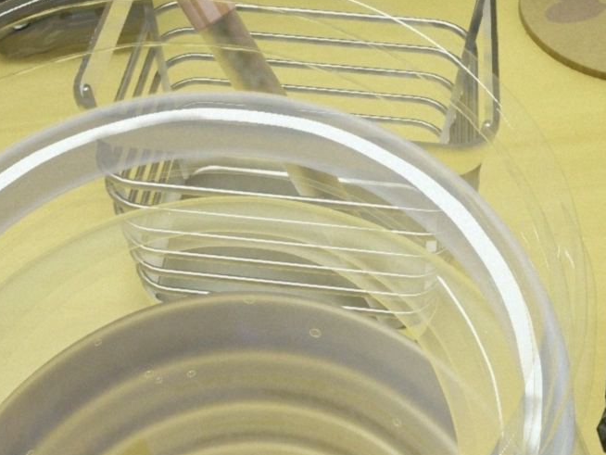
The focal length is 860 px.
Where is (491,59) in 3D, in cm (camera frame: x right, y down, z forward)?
(4.8, -4.3, 22.0)

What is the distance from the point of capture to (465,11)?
0.394 metres

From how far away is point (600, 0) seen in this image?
1.287 ft

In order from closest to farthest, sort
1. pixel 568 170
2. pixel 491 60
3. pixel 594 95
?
pixel 491 60
pixel 568 170
pixel 594 95

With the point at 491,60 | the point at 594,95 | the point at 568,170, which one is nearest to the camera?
the point at 491,60

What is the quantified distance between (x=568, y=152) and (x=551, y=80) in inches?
1.66

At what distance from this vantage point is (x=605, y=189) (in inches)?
12.93

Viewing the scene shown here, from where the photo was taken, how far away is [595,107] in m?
0.356

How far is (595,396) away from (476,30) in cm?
12.2

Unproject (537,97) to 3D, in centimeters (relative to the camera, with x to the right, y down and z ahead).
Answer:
(9.9, -5.5, 35.9)

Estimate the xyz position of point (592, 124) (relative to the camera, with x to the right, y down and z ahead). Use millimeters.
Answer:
(118, -42, 350)

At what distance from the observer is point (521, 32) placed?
1.264ft

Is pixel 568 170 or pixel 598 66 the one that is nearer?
pixel 568 170

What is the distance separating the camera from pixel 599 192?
0.328m

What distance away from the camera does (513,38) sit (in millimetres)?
383

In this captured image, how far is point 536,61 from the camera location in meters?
0.373

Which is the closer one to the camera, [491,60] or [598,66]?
[491,60]

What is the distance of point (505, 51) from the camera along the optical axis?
0.377 metres

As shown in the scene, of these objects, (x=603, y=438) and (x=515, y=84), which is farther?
(x=515, y=84)

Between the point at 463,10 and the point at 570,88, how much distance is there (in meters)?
0.065

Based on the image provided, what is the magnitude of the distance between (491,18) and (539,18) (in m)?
0.168

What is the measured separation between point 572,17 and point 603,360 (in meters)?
0.173
